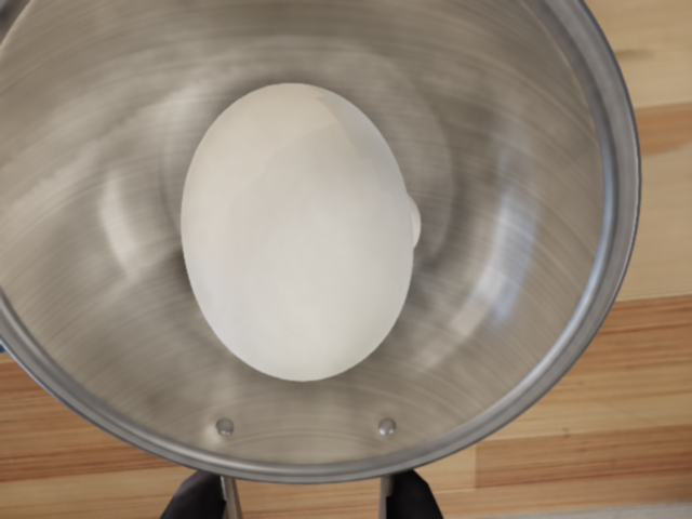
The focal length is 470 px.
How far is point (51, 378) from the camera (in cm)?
8.0
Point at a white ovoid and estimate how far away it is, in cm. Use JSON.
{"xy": [258, 202], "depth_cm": 5.8}
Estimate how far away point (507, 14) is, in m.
0.060
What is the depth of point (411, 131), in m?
0.088
